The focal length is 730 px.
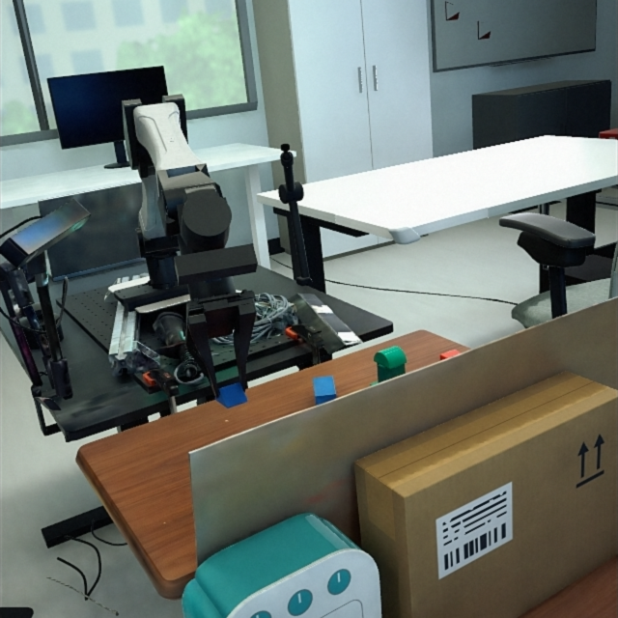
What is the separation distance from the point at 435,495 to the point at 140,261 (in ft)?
4.566

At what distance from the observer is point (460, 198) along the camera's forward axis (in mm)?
1824

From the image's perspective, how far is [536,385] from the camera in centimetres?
84.7

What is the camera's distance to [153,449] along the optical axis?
954 millimetres

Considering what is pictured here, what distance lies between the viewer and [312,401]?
1039 millimetres

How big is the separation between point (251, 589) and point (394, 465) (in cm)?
18.3

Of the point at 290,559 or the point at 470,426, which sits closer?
the point at 290,559

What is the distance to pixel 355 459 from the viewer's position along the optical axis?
739 millimetres

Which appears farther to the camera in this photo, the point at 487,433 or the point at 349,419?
the point at 487,433

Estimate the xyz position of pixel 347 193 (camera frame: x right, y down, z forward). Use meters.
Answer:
(0.106, -0.320, 2.031)

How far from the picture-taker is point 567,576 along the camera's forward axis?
836mm

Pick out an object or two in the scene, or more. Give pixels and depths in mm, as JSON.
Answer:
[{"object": "coiled grey cable", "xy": [259, 331], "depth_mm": 1310}, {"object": "blue triangular block", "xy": [234, 394], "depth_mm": 909}]

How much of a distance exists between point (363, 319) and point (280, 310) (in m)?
0.165

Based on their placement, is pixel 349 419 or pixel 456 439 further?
pixel 456 439

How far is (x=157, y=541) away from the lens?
30.28 inches

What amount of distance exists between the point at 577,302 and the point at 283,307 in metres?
0.838

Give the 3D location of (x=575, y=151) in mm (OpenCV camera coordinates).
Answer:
(843, -498, 2312)

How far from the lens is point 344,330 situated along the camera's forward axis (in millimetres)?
1292
